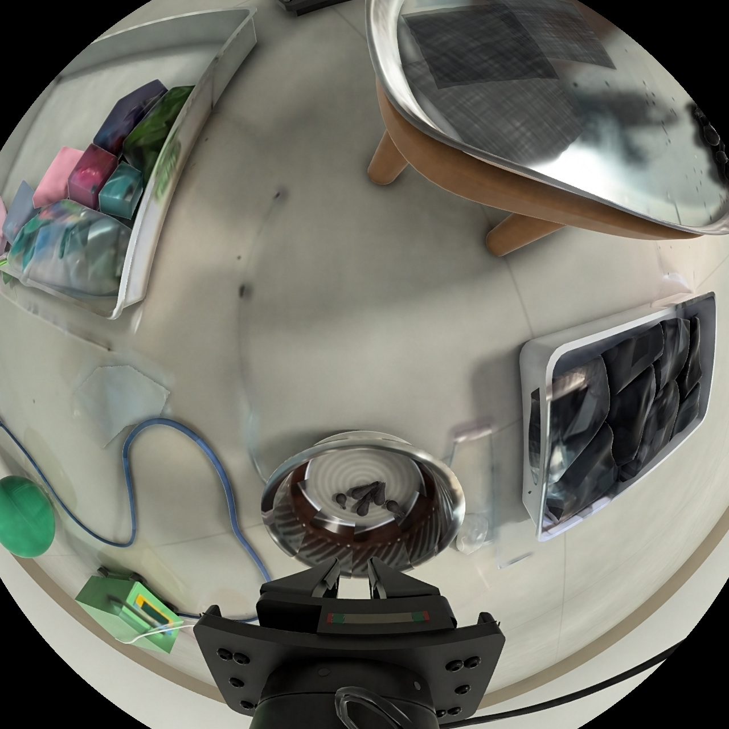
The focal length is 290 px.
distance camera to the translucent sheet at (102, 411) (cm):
25.5
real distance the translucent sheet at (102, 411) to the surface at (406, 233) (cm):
39.9
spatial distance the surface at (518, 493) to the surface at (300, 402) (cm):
26.8
